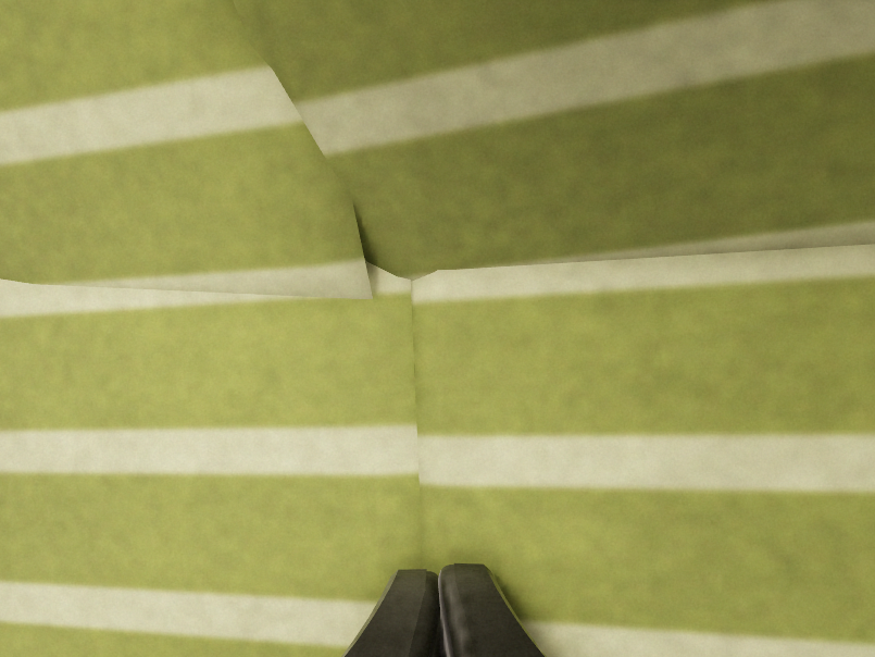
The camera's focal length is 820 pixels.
How do I reposition the tool tip sideways and up or down so it's aimed at the spot at (0, 200), in centimeters? Digits only. Positive means right and up.
Answer:
[-7, 6]
Would the spot at (1, 323) remain out ahead of the end effector after it moves 7.6cm forward? Yes or no?
Answer:
No.
By how much, and which way, is the spot at (1, 323) off to the side of the gripper, in centimeters? Digits only. Count right as positive.
Answer:
-7
Find the gripper-frame vertical offset from the pointing axis to the spot at (1, 323). Give it in centimeters. Digits only. Use signs: + is up.
Answer:
4
Along the tool's pointing axis, how far past the tip is the spot at (0, 200), in centimeters? Digits only.
Answer:
3
